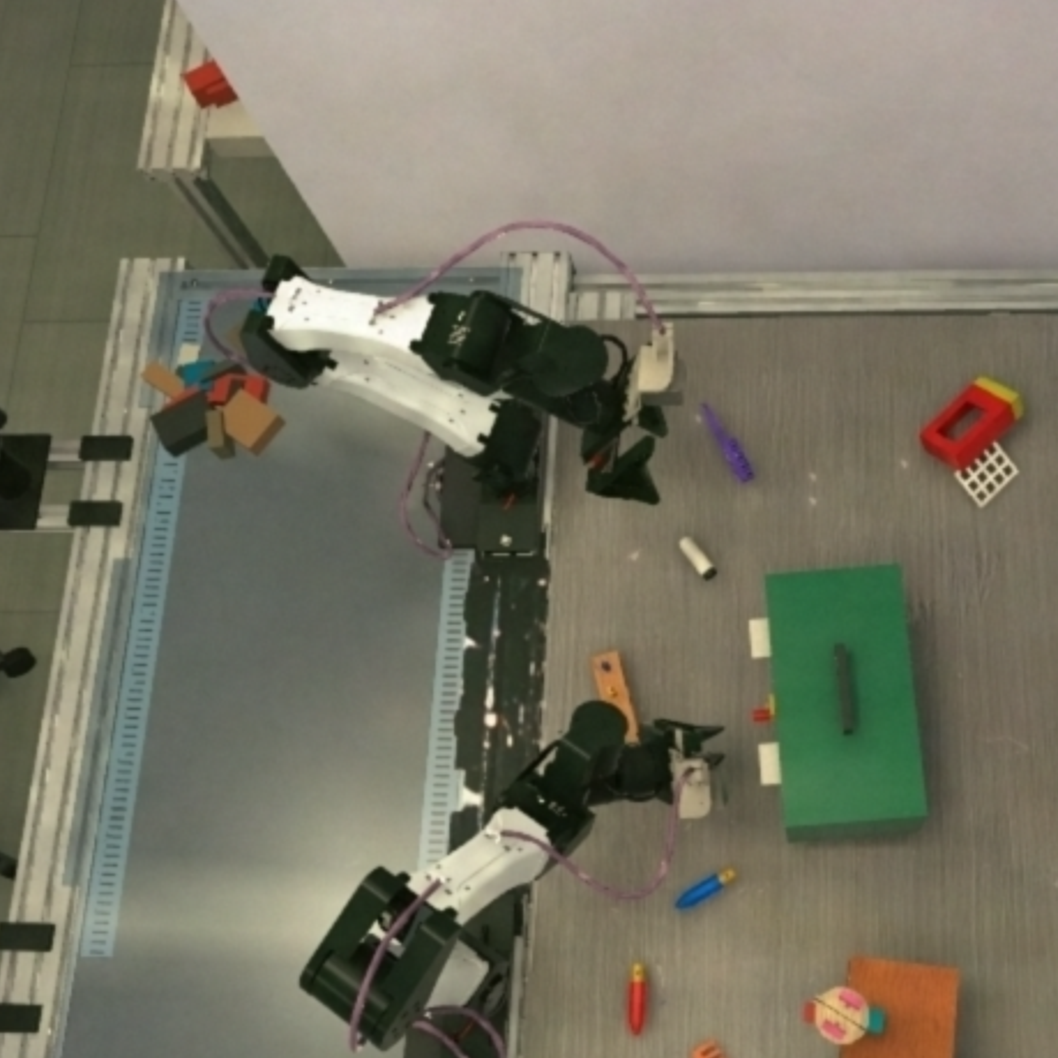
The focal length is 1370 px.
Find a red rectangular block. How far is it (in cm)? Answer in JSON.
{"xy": [994, 402], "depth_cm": 165.0}
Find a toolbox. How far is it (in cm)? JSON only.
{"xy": [863, 791], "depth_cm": 144.3}
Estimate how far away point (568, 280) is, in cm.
180.1
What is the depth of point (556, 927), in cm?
155.4
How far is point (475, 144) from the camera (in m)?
1.58
